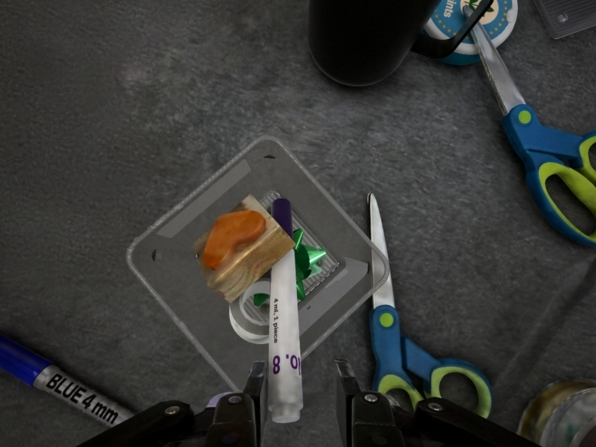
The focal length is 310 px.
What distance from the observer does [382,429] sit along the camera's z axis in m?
0.074

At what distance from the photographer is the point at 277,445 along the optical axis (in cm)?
21.9

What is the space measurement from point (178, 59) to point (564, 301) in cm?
35.6

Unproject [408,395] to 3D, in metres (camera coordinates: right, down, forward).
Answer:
(0.082, 0.127, 0.228)

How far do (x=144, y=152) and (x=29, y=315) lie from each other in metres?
0.144

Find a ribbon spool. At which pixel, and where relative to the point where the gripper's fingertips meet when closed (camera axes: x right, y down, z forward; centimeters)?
(545,411), offset (17.2, 5.7, 7.4)

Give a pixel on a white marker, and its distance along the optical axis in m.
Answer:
[290, 365], 0.138 m

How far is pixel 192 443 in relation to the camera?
9.0 cm

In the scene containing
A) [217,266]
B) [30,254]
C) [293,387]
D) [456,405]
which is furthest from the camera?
[30,254]

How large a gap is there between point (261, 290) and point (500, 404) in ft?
0.643

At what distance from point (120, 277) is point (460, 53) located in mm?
308

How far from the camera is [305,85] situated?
24.9 centimetres

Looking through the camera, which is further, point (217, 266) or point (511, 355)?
point (511, 355)

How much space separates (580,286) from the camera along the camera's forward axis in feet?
0.782

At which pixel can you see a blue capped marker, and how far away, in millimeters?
[49,383], 206 millimeters

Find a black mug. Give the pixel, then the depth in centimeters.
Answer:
(358, 35), 18.4 centimeters

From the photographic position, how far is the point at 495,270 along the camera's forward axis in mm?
239

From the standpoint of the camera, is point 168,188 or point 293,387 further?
point 168,188

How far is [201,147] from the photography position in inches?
9.46

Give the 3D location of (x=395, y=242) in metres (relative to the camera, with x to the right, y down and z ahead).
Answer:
(0.075, 0.015, 0.239)

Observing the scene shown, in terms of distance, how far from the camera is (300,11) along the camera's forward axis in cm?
25.4
